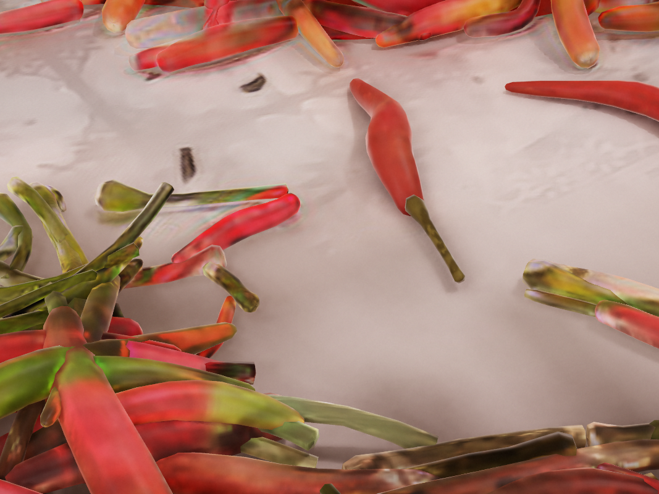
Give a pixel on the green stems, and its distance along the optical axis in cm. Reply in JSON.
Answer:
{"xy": [627, 304], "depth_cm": 24.7}

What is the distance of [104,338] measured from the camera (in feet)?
0.726

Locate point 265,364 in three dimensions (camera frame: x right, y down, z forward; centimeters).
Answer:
(-1.4, 2.5, 24.4)

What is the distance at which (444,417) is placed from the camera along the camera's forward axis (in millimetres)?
229

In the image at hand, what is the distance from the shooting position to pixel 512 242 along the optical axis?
27.4 centimetres

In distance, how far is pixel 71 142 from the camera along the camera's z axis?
1.051 feet

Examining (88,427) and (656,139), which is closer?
(88,427)

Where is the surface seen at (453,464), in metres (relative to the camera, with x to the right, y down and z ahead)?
(0.022, 0.039, 0.209)

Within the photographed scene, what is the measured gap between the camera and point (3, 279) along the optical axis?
0.872 ft

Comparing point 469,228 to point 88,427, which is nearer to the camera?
point 88,427

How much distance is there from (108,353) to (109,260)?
3.7cm

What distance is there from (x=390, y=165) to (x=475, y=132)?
39 millimetres

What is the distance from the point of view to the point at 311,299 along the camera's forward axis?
26.0cm

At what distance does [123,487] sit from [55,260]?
0.103m

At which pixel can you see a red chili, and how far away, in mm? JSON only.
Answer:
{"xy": [395, 147], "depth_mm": 287}

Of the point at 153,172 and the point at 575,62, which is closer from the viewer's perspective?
the point at 153,172

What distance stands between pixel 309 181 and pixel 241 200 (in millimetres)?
20

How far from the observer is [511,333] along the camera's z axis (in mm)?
248

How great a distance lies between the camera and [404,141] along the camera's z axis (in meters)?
0.290
